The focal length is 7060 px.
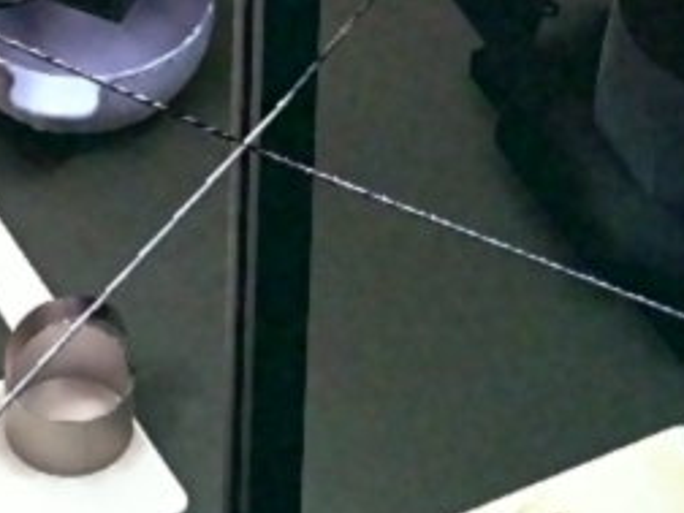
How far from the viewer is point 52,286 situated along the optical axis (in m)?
3.00

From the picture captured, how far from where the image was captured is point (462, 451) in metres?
2.94

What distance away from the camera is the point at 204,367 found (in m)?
2.97

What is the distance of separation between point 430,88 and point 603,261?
0.15 metres

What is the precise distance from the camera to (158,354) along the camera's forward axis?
297.2 cm

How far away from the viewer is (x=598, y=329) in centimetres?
298.8

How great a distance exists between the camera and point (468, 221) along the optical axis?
9.942ft

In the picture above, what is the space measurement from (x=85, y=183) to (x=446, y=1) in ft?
0.64

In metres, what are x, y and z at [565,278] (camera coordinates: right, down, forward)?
(0.095, 0.009, 3.008)

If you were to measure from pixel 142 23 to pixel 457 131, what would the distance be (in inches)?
5.90

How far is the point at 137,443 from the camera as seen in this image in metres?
2.93

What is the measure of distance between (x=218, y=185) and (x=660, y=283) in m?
0.20

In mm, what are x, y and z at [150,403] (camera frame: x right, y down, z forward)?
(-80, 61, 2953)

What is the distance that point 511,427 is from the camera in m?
2.95
